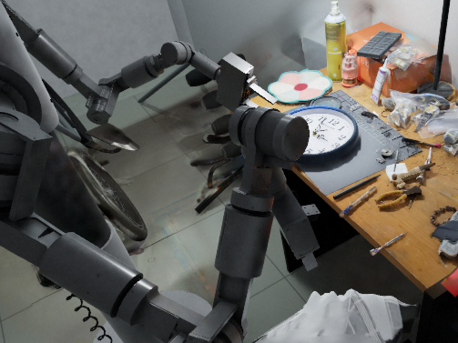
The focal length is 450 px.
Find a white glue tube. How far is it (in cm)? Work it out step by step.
Position in the image: (377, 86)
Endpoints: (373, 102), (384, 67)
Size in the image = √((384 − 373)² + (102 − 67)²) = 37 px
True size ≈ 11.6 cm
Depth = focal length × true size / size in the image = 450 × 11.6 / 37 = 141.1 cm
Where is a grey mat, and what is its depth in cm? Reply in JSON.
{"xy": [359, 167], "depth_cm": 122.3}
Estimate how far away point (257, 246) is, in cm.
63.4
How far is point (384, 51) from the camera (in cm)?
139.2
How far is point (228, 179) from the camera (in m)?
2.575
